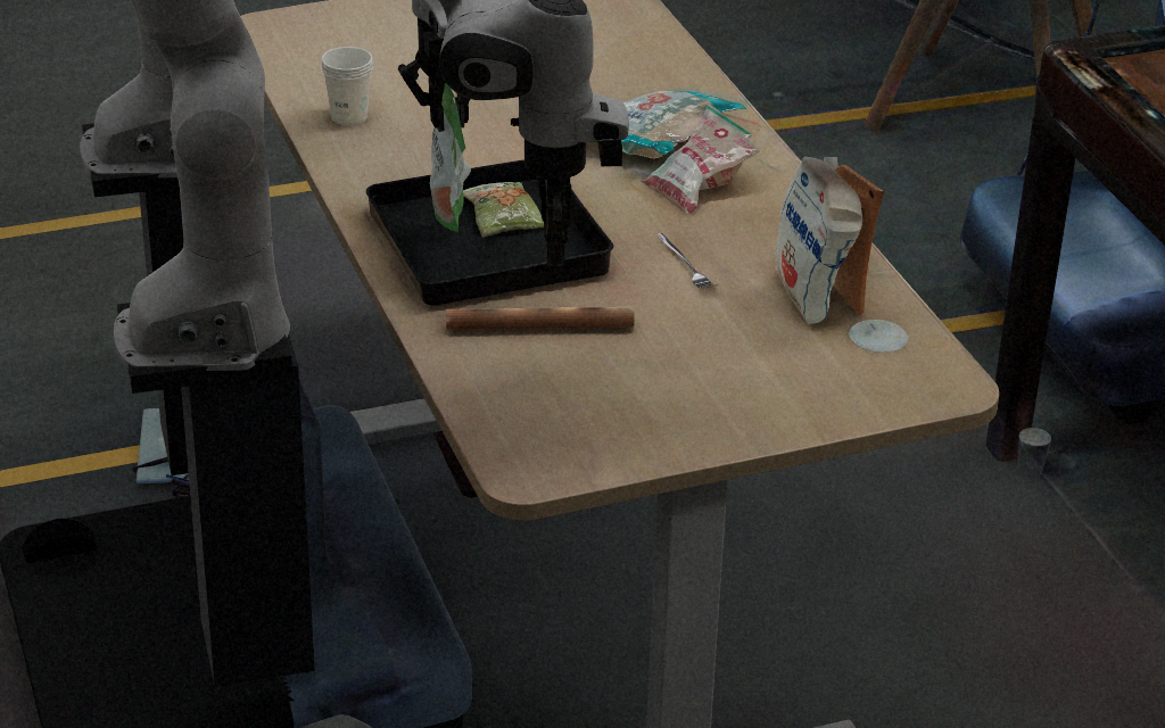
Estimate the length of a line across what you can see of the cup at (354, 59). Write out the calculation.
Real size ~ 7.4 cm
Opposite edges: (322, 59), (372, 59)
Size in the image = 372 - 322 = 50 px
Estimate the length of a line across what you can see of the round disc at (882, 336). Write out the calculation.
Real size ~ 7.8 cm
Opposite edges: (848, 336), (907, 336)
Size in the image = 907 - 848 = 59 px
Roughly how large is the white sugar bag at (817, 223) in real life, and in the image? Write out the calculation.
Real size ~ 17.7 cm
Opposite edges: (789, 296), (838, 174)
Size in the image = sqrt((838 - 789)**2 + (296 - 174)**2) = 131 px
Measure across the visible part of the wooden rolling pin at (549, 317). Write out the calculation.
Real size ~ 24.6 cm
Opposite edges: (446, 319), (634, 317)
Size in the image = sqrt((634 - 446)**2 + (319 - 317)**2) = 188 px
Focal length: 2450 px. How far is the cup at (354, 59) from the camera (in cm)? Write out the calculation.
Distance = focal length * real size / size in the image = 2450 * 7.4 / 50 = 362.6 cm
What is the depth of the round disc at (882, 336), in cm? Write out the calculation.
Distance = focal length * real size / size in the image = 2450 * 7.8 / 59 = 323.9 cm
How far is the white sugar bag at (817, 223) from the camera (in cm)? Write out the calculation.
Distance = focal length * real size / size in the image = 2450 * 17.7 / 131 = 331.0 cm
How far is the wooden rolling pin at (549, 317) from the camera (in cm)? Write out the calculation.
Distance = focal length * real size / size in the image = 2450 * 24.6 / 188 = 320.6 cm
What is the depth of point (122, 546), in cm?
386.9
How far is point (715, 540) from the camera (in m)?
3.275
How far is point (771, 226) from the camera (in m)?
3.439
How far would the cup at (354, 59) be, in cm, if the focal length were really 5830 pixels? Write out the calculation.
Distance = focal length * real size / size in the image = 5830 * 7.4 / 50 = 862.8 cm
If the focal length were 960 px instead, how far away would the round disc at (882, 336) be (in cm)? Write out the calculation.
Distance = focal length * real size / size in the image = 960 * 7.8 / 59 = 126.9 cm
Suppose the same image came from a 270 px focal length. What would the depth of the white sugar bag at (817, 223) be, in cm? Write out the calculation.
Distance = focal length * real size / size in the image = 270 * 17.7 / 131 = 36.5 cm
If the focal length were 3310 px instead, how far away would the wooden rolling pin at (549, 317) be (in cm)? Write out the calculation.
Distance = focal length * real size / size in the image = 3310 * 24.6 / 188 = 433.1 cm
